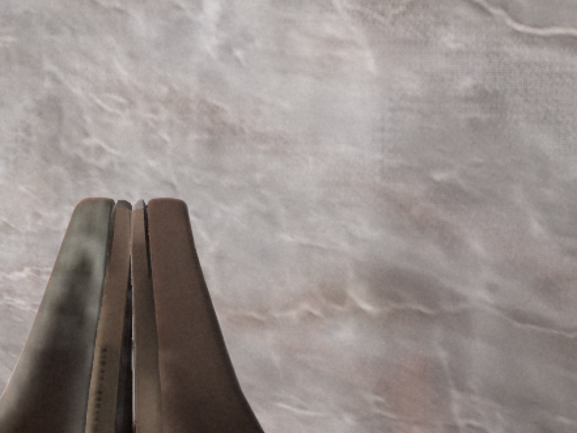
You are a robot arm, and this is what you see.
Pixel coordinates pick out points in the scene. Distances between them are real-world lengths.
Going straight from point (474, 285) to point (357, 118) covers three centimetres.
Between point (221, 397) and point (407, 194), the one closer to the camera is point (221, 397).
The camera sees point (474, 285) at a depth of twenty-five centimetres.
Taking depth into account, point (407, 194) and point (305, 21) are three centimetres apart.
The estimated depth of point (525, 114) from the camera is twenty-three centimetres.
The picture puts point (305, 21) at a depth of twenty-five centimetres.
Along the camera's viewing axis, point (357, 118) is twenty-five centimetres out.
